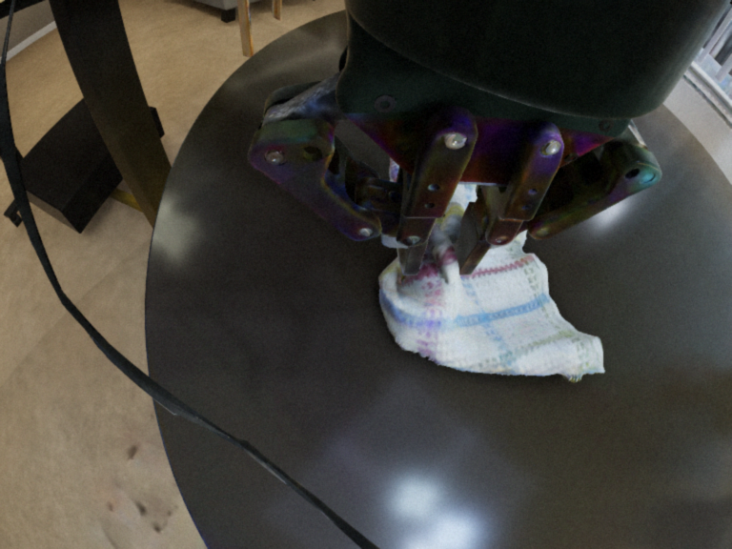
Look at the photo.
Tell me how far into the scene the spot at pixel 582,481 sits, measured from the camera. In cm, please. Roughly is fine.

15 centimetres, roughly.

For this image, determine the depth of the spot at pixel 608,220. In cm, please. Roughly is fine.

Estimated at 25 centimetres.

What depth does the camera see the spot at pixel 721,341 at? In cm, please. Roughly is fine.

Around 22 centimetres.

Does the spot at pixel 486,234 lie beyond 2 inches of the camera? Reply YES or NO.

YES

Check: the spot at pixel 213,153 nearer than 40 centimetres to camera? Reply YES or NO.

YES

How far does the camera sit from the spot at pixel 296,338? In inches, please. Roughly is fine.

Estimated at 7 inches.

